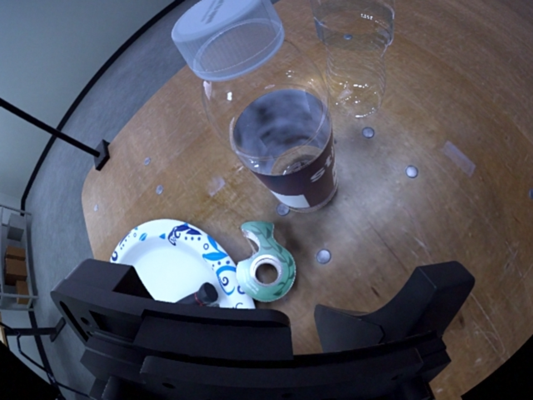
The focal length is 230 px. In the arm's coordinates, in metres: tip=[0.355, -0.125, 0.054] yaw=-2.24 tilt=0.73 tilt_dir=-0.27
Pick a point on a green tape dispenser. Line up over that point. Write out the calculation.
Green tape dispenser: at (260, 232)
Where the gripper would land: (287, 297)
Gap right in the image: about -0.020 m
Gap up in the image: about 0.062 m
Image right, in the arm's axes = (cos(yaw), sin(yaw)) = (cos(-2.24), sin(-2.24)) = (-0.620, -0.784)
Image up, in the arm's axes = (-sin(yaw), cos(yaw)) = (0.784, -0.620)
Move = gap right * image right + gap up * image up = -0.020 * (-0.620, -0.784) + 0.062 * (0.784, -0.620) = (0.061, -0.023) m
Target = tip + move = (0.355, -0.125) + (0.061, -0.023) = (0.416, -0.148) m
Length of the move = sqrt(0.061^2 + (-0.023)^2) = 0.065 m
Already lined up (within 0.02 m)? 0.065 >= 0.02, so no
